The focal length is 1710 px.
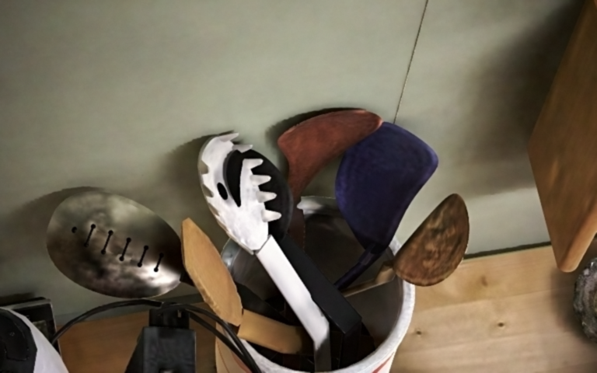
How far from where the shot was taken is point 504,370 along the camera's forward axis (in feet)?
4.48

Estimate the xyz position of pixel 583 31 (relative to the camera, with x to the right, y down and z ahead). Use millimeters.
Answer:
(175, -95, 1050)

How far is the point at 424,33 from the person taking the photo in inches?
40.97

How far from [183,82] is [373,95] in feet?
0.44

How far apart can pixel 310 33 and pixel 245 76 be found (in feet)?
0.19

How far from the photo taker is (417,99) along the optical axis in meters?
1.12

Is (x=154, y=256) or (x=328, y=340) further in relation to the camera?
(x=328, y=340)

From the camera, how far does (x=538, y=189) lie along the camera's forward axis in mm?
1217

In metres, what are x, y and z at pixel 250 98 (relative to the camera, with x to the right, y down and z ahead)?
(-0.030, -0.055, 1.077)

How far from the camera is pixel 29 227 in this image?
3.933 feet

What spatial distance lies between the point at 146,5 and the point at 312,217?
0.33m

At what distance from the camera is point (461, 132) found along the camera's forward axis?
118.6 cm

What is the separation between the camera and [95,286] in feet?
3.72

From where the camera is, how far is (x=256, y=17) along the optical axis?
0.98 m

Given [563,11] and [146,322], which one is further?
[146,322]

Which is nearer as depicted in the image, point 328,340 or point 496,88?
point 496,88

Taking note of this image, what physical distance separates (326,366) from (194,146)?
220 millimetres
